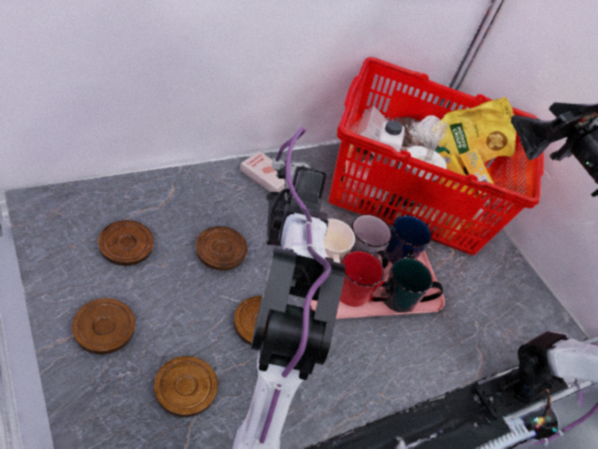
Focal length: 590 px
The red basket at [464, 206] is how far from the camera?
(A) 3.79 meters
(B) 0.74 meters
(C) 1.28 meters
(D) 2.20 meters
C
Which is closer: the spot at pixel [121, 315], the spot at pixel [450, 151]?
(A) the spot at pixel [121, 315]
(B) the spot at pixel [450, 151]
A
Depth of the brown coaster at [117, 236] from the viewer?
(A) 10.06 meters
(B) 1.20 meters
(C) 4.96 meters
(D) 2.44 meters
B
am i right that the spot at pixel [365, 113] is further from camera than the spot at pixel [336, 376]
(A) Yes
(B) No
A
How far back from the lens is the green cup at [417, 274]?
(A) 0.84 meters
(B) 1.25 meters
B
